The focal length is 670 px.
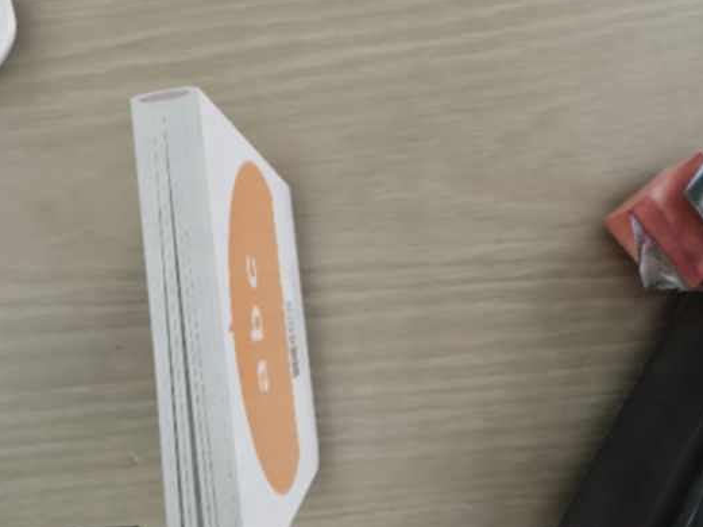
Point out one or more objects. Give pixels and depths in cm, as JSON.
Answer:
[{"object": "book", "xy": [205, 225], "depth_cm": 12.1}, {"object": "small red block", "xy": [672, 233], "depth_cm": 18.5}]

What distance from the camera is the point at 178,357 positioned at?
120 millimetres

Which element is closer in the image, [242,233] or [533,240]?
[242,233]

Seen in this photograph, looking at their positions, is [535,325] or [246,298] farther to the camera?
[535,325]

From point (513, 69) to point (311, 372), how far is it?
0.120 m

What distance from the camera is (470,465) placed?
0.213 m

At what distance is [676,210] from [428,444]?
10.4 cm

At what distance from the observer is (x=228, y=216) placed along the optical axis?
0.134 m

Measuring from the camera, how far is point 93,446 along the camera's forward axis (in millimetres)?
222

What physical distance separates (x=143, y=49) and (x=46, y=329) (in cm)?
9.7

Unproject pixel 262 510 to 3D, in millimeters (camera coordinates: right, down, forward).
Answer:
(-17, 48, 132)

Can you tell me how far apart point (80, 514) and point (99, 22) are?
0.160 m

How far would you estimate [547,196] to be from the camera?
0.216 metres

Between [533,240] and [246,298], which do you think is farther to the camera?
[533,240]

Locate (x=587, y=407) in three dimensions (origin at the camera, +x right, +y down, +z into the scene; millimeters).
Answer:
(76, 47, 211)

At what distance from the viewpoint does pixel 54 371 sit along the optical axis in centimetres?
22.4

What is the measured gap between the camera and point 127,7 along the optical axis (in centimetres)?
23.0

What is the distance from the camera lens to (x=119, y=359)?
0.732ft
